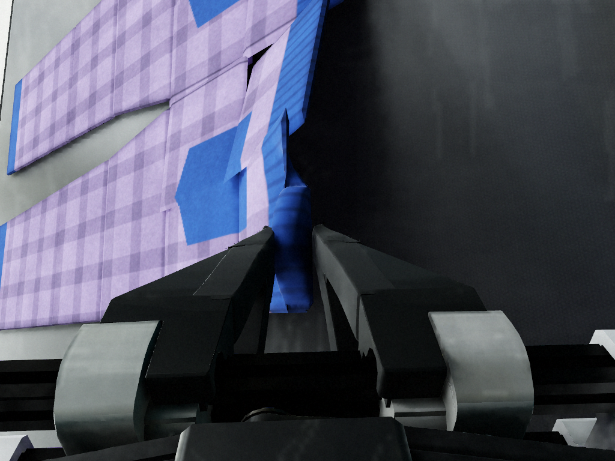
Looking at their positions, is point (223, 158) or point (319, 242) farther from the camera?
point (223, 158)

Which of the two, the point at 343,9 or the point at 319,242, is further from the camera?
the point at 343,9

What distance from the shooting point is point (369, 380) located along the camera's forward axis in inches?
3.38

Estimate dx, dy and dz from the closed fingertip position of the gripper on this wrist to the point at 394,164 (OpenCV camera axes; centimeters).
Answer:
(4.7, -3.5, 4.7)

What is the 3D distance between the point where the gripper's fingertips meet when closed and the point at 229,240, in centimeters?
9.8

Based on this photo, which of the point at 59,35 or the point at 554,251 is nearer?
the point at 554,251

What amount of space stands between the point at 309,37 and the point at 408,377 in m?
0.186

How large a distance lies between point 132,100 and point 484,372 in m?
0.370

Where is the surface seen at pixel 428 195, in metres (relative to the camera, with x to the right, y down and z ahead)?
(0.055, -0.016, 0.200)

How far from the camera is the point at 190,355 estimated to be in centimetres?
7.9

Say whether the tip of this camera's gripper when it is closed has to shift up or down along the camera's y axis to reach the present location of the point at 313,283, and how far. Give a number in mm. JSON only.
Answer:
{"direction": "down", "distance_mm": 24}

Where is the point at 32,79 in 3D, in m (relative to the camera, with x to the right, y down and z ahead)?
(-0.328, -0.180, 0.531)

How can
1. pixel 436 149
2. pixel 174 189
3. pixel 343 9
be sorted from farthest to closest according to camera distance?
pixel 174 189
pixel 343 9
pixel 436 149

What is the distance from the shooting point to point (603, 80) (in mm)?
163

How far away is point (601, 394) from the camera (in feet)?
0.299

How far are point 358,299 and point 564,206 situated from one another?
11.5 centimetres

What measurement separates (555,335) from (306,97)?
13.8 cm

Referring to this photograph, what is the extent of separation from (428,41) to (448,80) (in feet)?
0.080

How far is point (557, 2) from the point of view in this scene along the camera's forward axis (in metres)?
0.177

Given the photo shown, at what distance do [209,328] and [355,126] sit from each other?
16.9 centimetres

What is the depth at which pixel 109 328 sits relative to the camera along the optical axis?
0.084m

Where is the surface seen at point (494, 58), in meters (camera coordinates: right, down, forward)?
(0.080, -0.074, 0.191)

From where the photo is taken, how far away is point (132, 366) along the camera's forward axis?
76 mm

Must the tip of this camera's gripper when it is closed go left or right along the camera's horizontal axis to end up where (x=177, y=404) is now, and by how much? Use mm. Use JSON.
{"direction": "left", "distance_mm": 18}

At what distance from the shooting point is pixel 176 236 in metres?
0.302

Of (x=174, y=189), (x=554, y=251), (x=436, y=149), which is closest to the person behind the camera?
(x=554, y=251)

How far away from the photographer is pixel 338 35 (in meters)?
0.248
